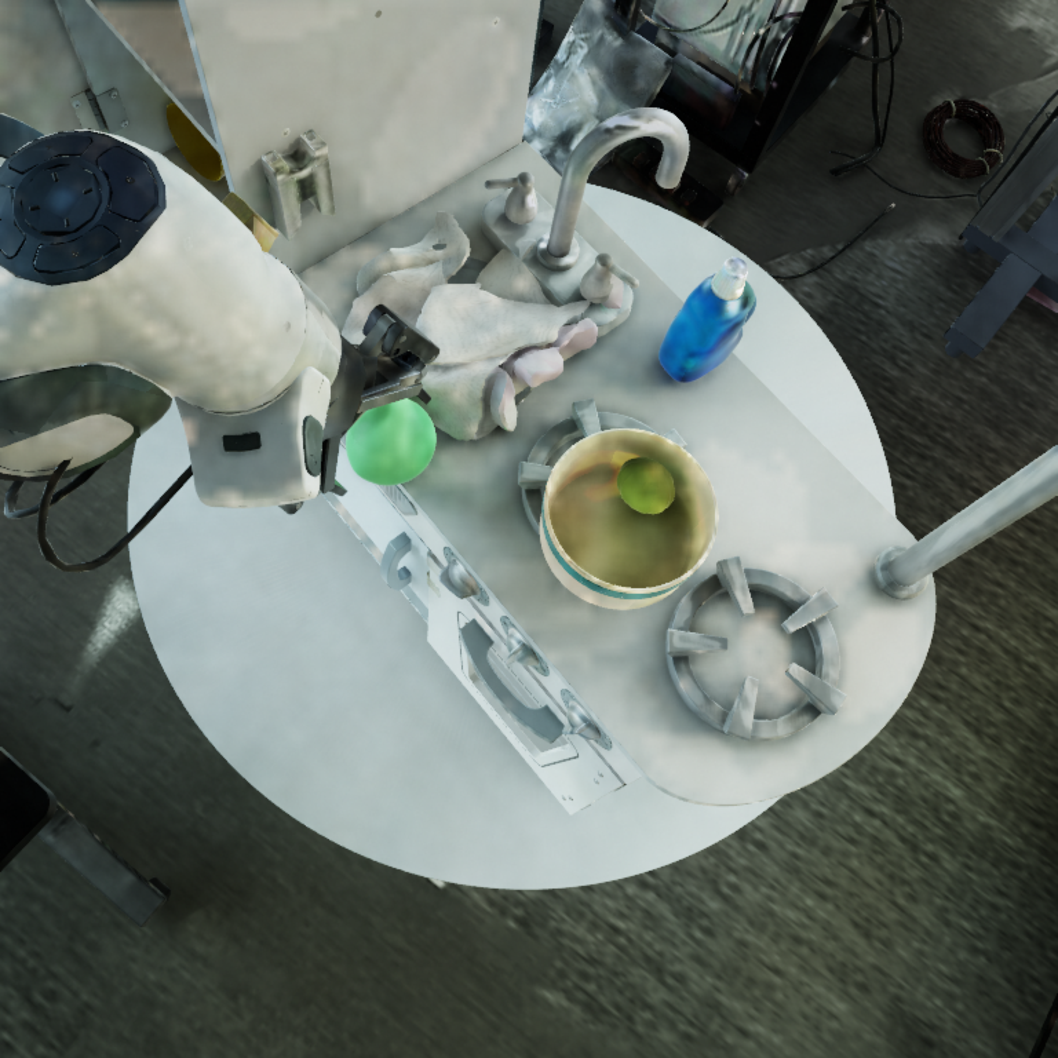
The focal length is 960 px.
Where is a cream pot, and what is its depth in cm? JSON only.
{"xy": [599, 553], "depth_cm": 71.8}
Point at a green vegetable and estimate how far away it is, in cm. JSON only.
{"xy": [644, 480], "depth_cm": 70.1}
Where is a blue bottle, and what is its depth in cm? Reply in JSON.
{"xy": [715, 318], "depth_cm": 72.8}
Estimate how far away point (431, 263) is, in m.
0.808
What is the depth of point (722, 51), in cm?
219.3
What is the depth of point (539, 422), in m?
0.784
